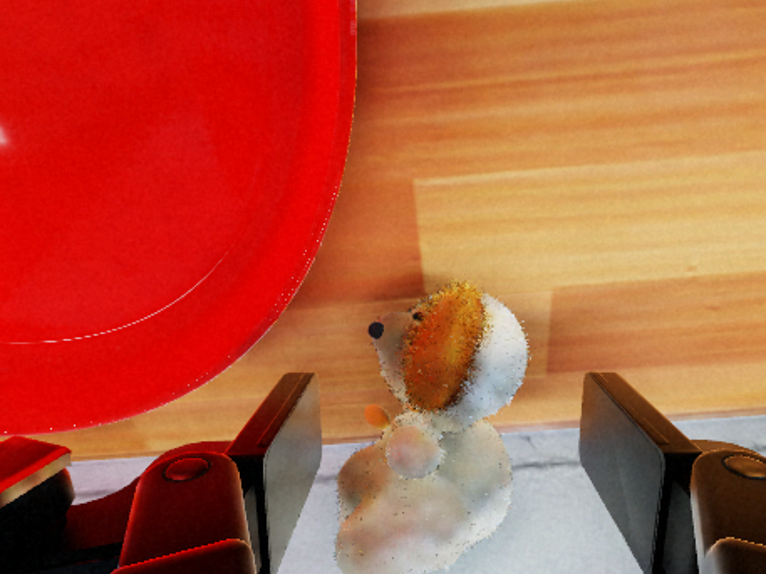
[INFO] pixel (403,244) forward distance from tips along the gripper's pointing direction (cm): 0.8
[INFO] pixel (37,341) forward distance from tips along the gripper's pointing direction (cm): 1.3
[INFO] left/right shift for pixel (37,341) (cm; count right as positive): -10.3
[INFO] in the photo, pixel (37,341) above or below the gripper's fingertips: above
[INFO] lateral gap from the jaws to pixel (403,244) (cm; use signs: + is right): -1.1
